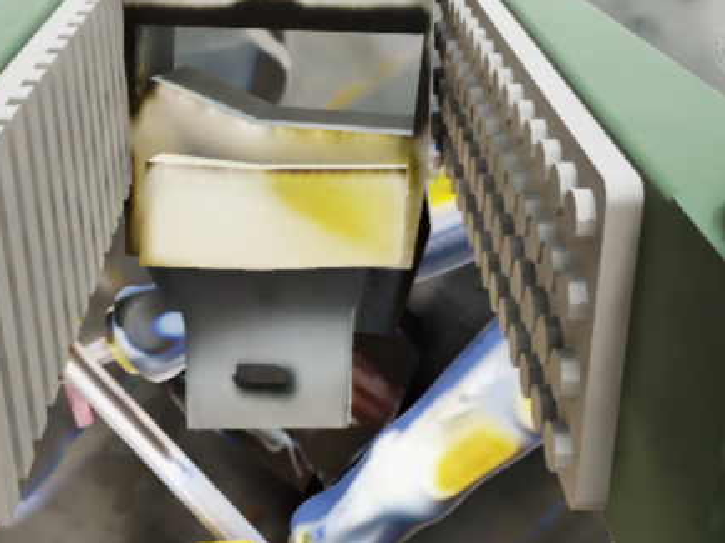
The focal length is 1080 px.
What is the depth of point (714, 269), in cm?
4.7
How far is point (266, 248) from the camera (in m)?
0.111
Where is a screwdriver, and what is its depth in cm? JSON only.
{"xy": [448, 431], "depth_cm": 20.4}
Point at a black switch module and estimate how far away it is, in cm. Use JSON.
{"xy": [318, 233], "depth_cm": 11.0}
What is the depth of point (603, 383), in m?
0.061
